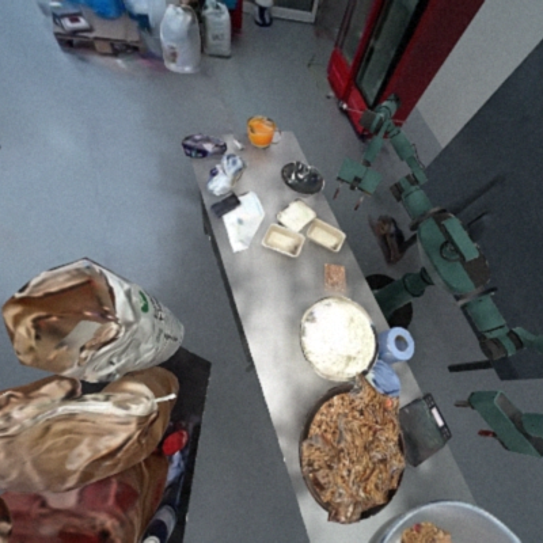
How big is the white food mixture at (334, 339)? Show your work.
Physical size ≈ 29.2 cm
Endpoints: (304, 324), (373, 358)
Size in the image = √((373 − 304)² + (358 − 324)²) = 77 px
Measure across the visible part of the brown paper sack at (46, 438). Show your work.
Physical size ≈ 29.8 cm
Endpoints: (32, 382), (60, 492)
Size in the image = √((60 − 32)² + (492 − 382)²) = 114 px
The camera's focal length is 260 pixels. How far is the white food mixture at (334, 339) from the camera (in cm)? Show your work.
Distance from the camera = focal length × physical size ÷ size in the image = 260 × 29.2 ÷ 77 = 98.6 cm
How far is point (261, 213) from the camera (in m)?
1.29
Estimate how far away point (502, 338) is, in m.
0.97
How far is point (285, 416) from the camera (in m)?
0.95
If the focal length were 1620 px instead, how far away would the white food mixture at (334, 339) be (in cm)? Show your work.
Distance from the camera = focal length × physical size ÷ size in the image = 1620 × 29.2 ÷ 77 = 614.3 cm
